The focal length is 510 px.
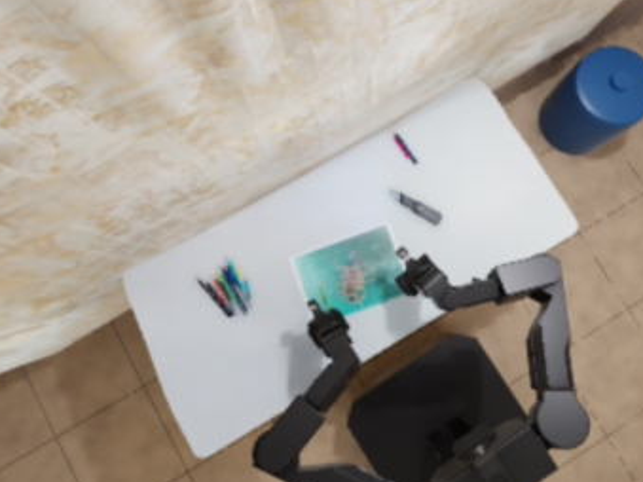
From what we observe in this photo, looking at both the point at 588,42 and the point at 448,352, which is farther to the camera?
the point at 588,42

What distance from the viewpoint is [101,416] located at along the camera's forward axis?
7.277 ft

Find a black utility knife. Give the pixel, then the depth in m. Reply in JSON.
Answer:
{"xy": [422, 209], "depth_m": 1.518}

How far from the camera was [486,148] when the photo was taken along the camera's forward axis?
5.123 feet

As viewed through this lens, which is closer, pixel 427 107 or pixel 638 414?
pixel 427 107

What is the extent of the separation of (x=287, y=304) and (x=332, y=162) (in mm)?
457

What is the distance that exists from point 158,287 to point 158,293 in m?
0.017

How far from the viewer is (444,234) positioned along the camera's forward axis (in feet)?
5.010

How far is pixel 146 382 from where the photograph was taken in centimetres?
223.0

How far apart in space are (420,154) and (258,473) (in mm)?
1485

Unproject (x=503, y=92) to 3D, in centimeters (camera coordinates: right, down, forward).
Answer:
(86.2, -70.5, 232.8)

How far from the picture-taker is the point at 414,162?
1.557 meters

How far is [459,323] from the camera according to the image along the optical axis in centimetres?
220.8

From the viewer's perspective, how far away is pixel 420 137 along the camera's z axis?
157.6 cm

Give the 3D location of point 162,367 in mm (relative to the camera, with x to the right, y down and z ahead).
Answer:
(-455, 362, 1505)

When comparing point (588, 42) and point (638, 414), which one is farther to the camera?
point (588, 42)

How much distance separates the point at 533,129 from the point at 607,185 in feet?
1.410

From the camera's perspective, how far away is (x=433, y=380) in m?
1.947
